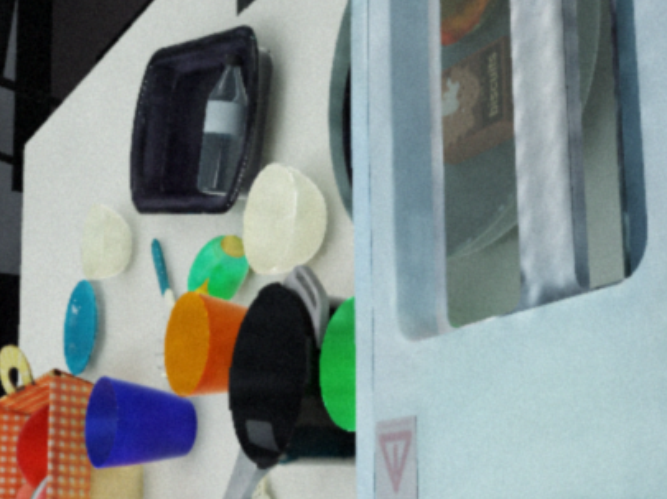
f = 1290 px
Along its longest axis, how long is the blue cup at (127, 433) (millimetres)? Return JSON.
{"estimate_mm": 101}

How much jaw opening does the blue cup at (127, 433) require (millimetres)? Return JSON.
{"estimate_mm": 68}

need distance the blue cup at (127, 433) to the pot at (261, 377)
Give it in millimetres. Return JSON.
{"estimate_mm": 218}

